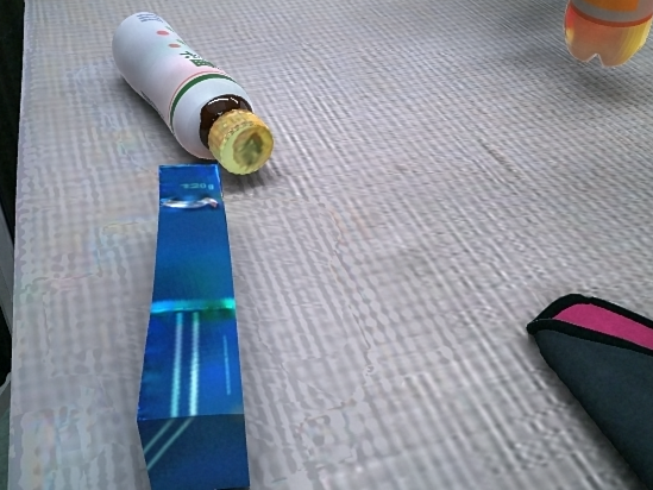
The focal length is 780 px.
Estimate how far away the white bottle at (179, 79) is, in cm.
61.0
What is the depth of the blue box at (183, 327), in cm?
35.1
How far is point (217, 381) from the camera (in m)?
0.33
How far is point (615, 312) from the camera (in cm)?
42.8
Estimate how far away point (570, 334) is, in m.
0.39
